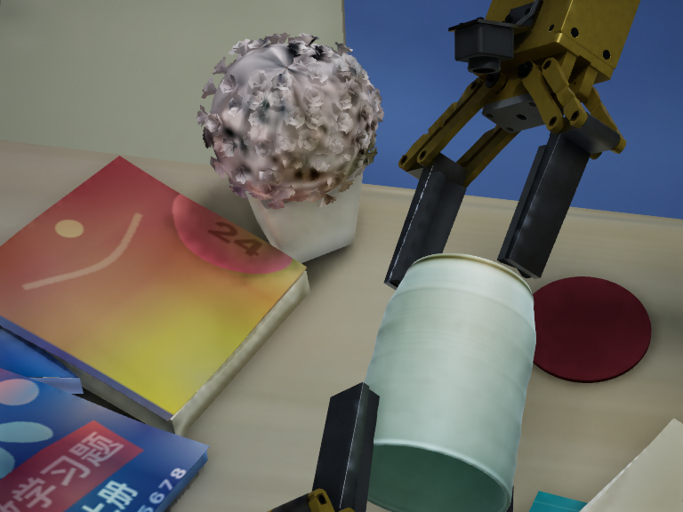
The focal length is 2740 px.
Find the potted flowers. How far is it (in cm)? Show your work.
Location: (288, 132)
Edge pixels: (196, 120), (368, 164)
Apparent span = sqrt((368 - 196)^2 + (164 - 120)^2) = 178 px
Actual span ≈ 12.5 cm
Distance = focal length * actual span / apparent span = 2740 * 12.5 / 178 = 192.4 cm
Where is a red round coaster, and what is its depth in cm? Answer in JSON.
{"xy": [573, 325], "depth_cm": 189.4}
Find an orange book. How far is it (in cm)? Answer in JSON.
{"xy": [196, 289], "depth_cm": 191.0}
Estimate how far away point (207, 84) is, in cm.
189.0
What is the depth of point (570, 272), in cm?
193.0
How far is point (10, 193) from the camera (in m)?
2.011
